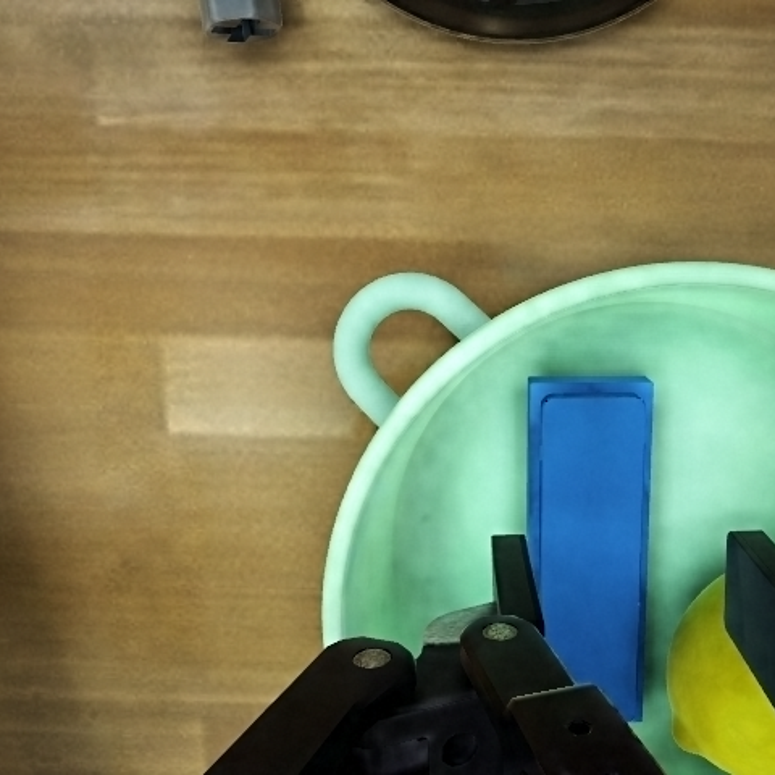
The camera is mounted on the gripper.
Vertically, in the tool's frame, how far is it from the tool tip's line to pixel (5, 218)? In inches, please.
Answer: Up 2.8 inches
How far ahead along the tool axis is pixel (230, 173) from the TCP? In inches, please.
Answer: 2.6 inches
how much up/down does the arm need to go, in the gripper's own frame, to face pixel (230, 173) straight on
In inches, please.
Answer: Up 3.2 inches
